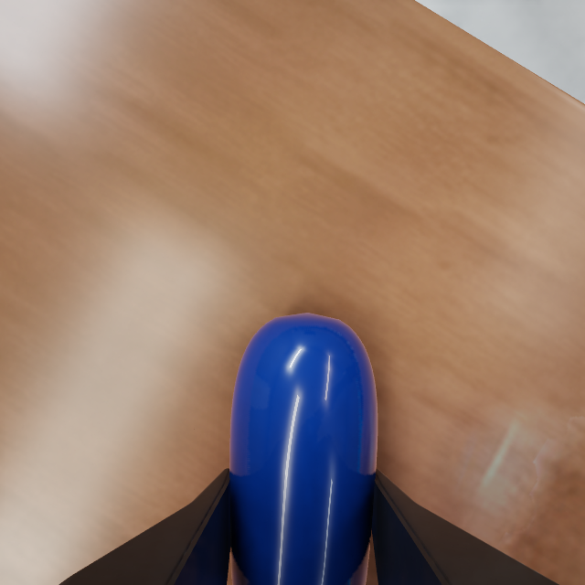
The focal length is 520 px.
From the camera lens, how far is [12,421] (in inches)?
6.67

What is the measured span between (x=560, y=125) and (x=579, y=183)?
0.82 inches

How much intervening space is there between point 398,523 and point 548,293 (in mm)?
101

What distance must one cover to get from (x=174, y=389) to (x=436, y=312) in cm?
9.1

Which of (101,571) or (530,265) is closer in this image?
(101,571)

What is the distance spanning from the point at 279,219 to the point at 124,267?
0.176ft

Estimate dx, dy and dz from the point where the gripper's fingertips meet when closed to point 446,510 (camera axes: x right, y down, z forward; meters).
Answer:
(0.047, 0.014, 0.020)

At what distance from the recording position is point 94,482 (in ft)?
0.556

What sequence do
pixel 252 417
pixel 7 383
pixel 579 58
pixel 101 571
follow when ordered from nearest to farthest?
pixel 101 571 < pixel 252 417 < pixel 7 383 < pixel 579 58

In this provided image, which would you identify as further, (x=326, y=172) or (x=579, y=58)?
(x=579, y=58)

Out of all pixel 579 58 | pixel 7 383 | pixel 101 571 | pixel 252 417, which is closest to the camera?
pixel 101 571

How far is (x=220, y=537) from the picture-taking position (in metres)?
0.129

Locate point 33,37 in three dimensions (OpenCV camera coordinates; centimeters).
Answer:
(-8.7, -8.6, 17.5)

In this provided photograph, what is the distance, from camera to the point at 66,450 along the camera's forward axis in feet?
0.556

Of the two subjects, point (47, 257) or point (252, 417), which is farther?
point (47, 257)

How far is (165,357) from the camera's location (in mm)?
172

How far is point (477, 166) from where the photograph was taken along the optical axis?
0.583 feet

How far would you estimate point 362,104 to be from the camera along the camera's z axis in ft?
0.582

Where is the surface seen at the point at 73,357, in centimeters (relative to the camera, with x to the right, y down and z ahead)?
(-7.2, 2.1, 17.1)

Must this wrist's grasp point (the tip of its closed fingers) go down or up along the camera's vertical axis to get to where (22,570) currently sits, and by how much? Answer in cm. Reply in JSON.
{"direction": "down", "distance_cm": 3.2}

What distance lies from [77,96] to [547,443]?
196 mm

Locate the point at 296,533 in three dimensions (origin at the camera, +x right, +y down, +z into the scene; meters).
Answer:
(0.001, 0.059, 0.129)

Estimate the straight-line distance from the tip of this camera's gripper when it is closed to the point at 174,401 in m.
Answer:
0.051

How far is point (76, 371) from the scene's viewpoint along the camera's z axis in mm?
171

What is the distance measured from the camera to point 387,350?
0.572 ft

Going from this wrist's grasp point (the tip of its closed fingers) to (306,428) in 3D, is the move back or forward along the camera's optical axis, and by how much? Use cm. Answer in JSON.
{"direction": "back", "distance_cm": 2.5}

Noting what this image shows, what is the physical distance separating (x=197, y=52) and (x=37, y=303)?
0.099m
